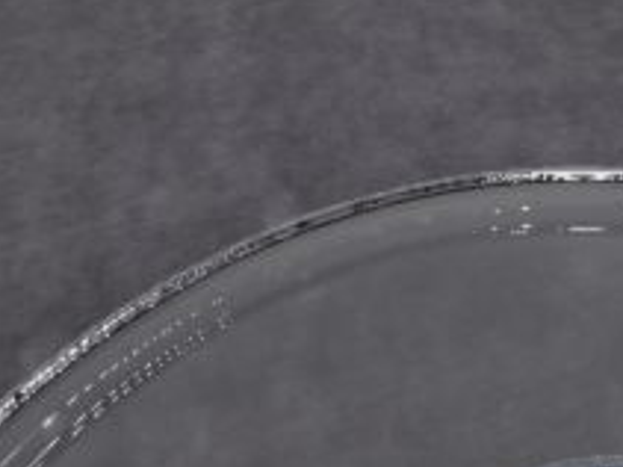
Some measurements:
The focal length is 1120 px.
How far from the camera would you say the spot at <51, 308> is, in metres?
roughly 0.299 metres
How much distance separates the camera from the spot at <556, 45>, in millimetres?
roughly 338 millimetres
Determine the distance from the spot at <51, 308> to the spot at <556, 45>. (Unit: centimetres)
roughly 16.2 centimetres
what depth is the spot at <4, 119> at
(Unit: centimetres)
roughly 35.0 centimetres
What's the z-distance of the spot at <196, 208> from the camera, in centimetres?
roughly 31.4 centimetres
